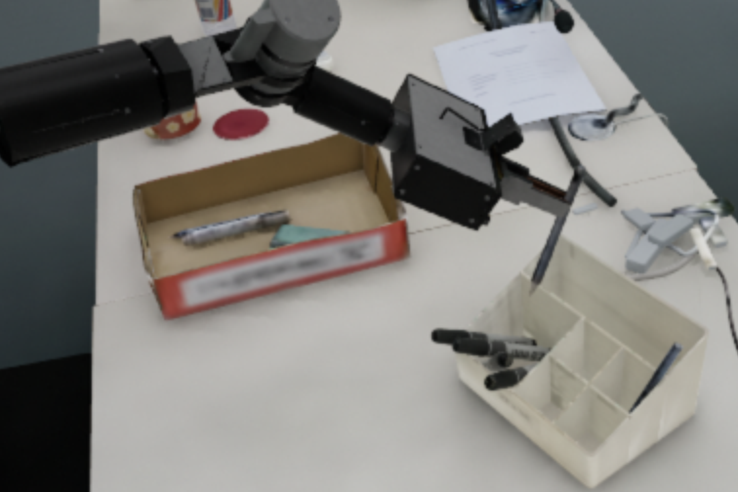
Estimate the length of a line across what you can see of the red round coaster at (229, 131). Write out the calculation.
Physical size ≈ 9.1 cm
Edges: (212, 128), (269, 120)
Size in pixels = √((269 - 212)² + (128 - 120)²) = 58 px
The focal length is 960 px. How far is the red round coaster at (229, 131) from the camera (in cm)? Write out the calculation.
Distance = focal length · physical size / size in pixels = 960 · 9.1 / 58 = 150.6 cm
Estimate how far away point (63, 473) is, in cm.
164.7
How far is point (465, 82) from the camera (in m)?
1.548
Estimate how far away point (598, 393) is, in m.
0.965
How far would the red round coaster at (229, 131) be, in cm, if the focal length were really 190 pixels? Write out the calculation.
Distance = focal length · physical size / size in pixels = 190 · 9.1 / 58 = 29.8 cm
